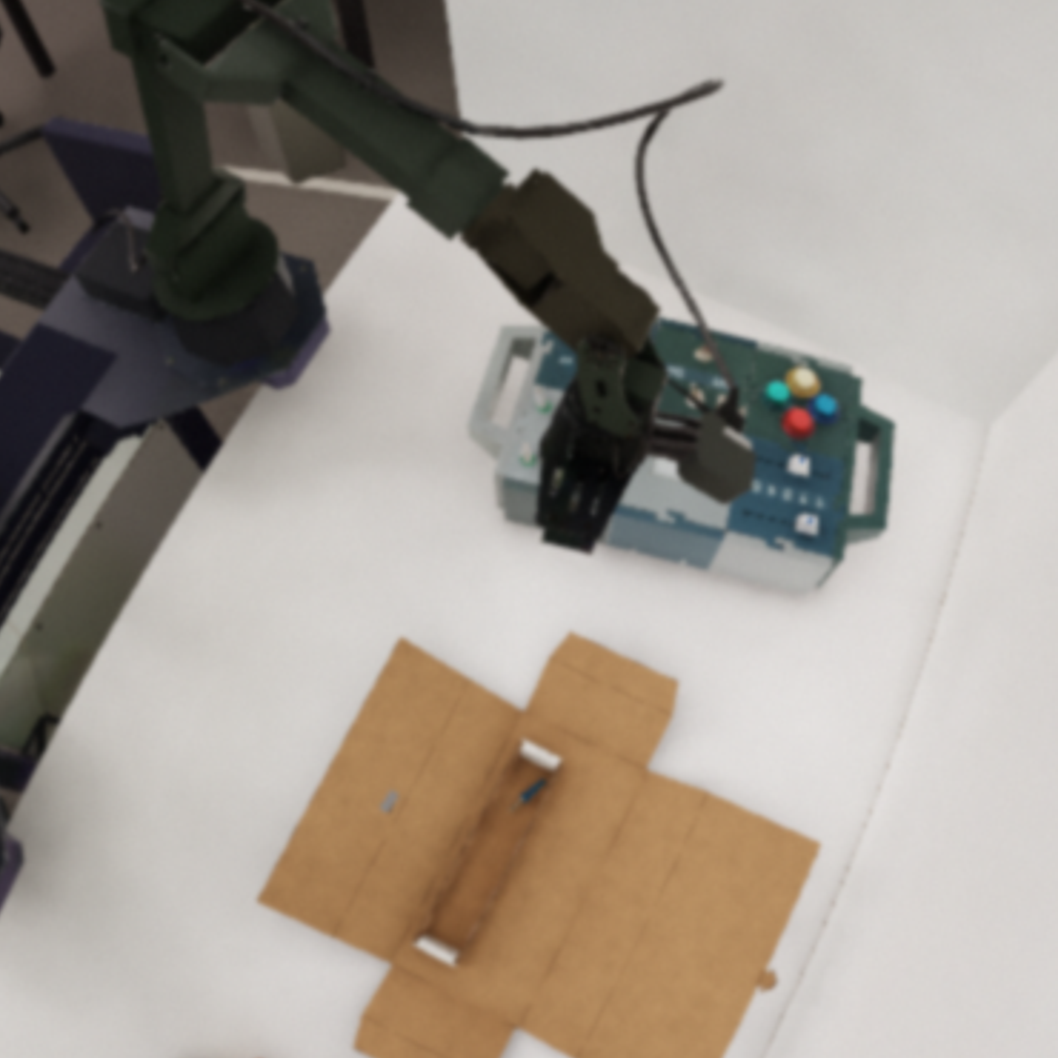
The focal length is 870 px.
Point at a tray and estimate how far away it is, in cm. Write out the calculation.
Location: (470, 887)
Opposite edges: (434, 954), (544, 749)
Span in pixels = √((544 − 434)² + (954 − 749)²) = 233 px
Physical span ≈ 19.8 cm
Distance from the camera = focal length × physical span ÷ span in pixels = 870 × 19.8 ÷ 233 = 73.9 cm
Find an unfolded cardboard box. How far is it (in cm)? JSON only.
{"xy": [661, 873], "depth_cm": 69.3}
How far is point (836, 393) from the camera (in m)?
0.788
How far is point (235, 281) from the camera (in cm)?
72.8
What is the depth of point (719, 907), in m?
0.653
